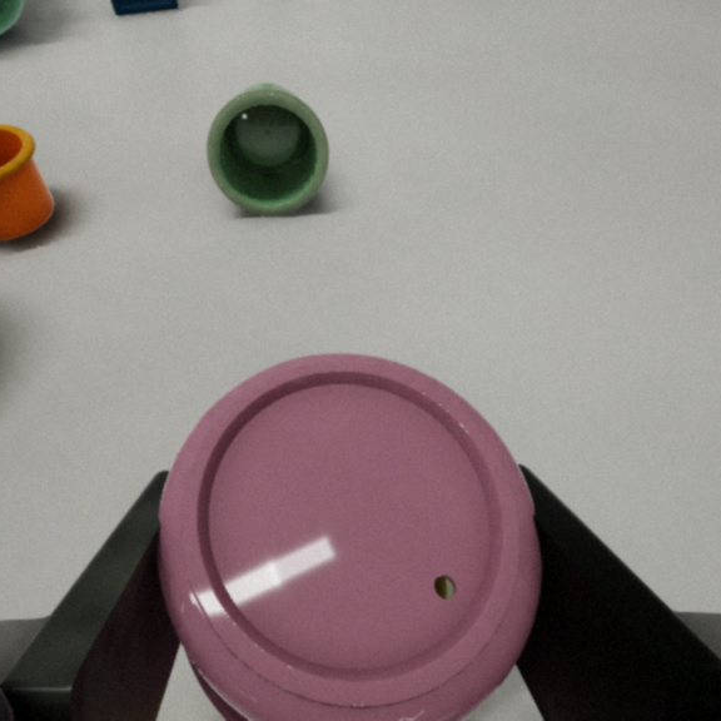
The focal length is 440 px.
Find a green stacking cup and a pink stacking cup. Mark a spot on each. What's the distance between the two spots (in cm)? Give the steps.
Green stacking cup: pixel (271, 174), depth ≈ 23.5 cm
Pink stacking cup: pixel (267, 532), depth ≈ 5.3 cm
Offset across the image ≈ 12.2 cm
Depth offset = 23.5 - 5.3 = 18.2 cm
Straight-line distance = √(offset across the image² + depth offset²) = √(12.2² + 18.2²) = 21.9 cm
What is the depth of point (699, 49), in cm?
34.4
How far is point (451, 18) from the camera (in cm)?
38.0
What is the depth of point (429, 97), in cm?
29.4
